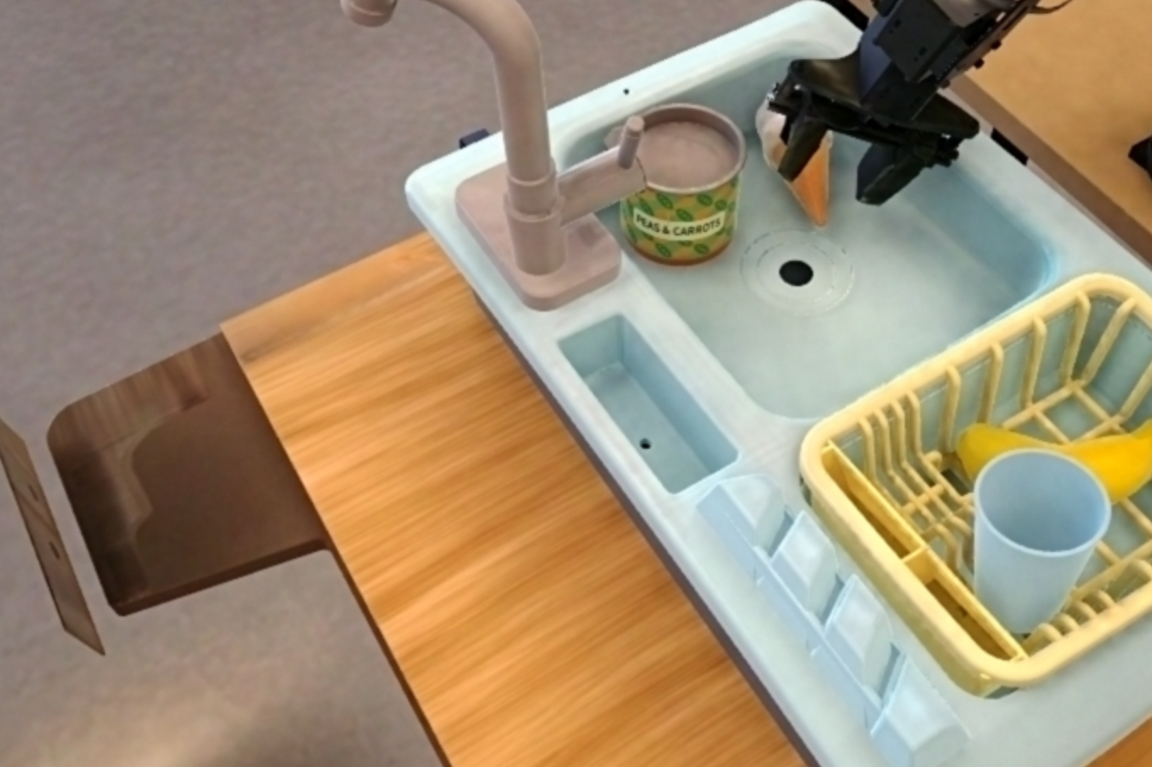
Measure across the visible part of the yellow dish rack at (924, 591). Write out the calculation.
Physical size: about 13.4 cm
Edges: (969, 337), (1145, 612)
Size in pixels = sqrt((1145 - 969)^2 + (612 - 337)^2) = 326 px
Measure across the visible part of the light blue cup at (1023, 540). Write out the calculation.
Physical size: about 4.6 cm
Edges: (974, 540), (1099, 540)
Size in pixels = 1099 - 974 = 125 px
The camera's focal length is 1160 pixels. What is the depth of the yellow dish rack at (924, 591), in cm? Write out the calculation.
Depth = focal length * physical size / size in pixels = 1160 * 13.4 / 326 = 47.7 cm
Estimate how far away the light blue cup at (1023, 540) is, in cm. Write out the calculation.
Depth = focal length * physical size / size in pixels = 1160 * 4.6 / 125 = 42.7 cm
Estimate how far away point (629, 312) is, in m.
0.53
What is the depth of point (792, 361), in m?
0.58
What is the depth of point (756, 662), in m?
0.43
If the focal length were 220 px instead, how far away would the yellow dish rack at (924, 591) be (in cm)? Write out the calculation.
Depth = focal length * physical size / size in pixels = 220 * 13.4 / 326 = 9.0 cm
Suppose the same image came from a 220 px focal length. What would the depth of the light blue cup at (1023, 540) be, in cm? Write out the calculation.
Depth = focal length * physical size / size in pixels = 220 * 4.6 / 125 = 8.1 cm
